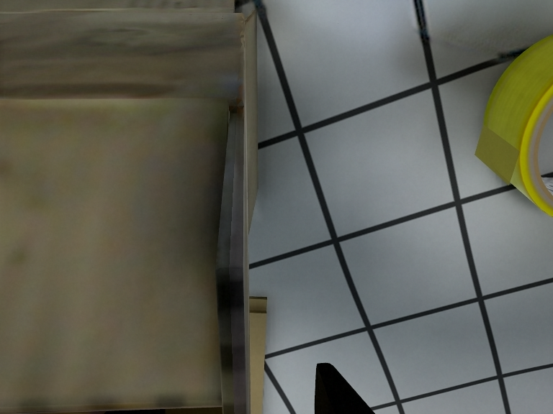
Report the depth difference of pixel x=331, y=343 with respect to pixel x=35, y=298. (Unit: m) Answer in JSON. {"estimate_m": 0.29}
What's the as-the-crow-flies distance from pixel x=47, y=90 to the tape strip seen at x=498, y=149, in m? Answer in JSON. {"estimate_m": 0.24}
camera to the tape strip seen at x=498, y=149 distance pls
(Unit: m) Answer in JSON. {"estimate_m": 0.28}
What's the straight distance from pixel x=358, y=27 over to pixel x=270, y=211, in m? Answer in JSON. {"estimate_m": 0.11}
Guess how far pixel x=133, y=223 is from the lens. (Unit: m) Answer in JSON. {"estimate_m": 0.08}
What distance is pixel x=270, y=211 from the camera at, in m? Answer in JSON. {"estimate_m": 0.32}
